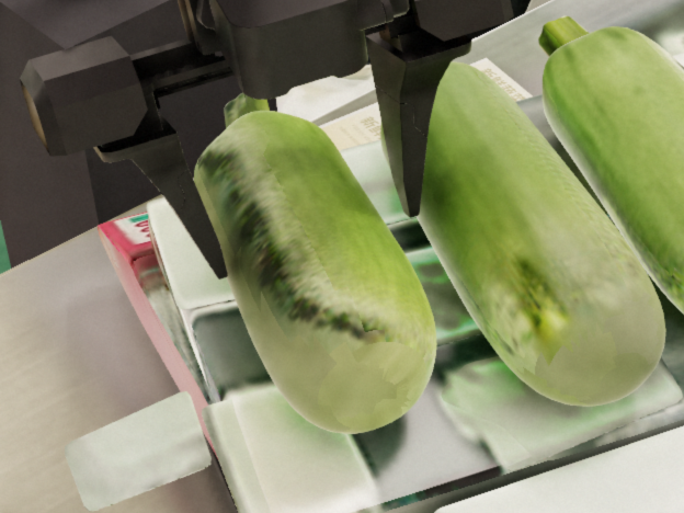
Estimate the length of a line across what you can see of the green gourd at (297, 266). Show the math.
Real span ~ 6.6 cm
Endpoints: (235, 300), (384, 221)
Span in pixels = sqrt((384 - 235)**2 + (300 - 221)**2) = 169 px
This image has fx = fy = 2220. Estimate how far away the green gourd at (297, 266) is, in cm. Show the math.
Distance from the camera = focal length * real span / span in pixels = 2220 * 6.6 / 169 = 86.7 cm
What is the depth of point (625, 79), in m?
0.932
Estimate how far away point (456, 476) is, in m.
0.845
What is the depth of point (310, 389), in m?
0.826
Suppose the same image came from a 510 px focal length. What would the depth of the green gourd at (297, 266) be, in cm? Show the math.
Distance from the camera = focal length * real span / span in pixels = 510 * 6.6 / 169 = 19.9 cm
